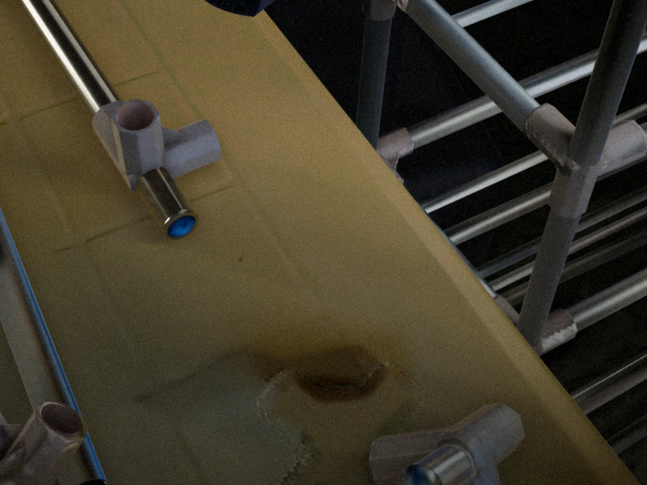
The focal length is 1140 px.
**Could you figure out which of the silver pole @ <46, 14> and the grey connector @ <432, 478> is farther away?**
the silver pole

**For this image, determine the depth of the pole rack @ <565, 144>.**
0.731 meters

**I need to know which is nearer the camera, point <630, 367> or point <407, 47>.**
point <630, 367>

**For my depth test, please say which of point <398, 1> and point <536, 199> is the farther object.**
point <536, 199>

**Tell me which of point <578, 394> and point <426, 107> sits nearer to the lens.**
point <578, 394>

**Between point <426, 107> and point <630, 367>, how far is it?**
0.449 meters

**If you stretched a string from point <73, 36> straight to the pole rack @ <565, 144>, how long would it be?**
0.322 meters

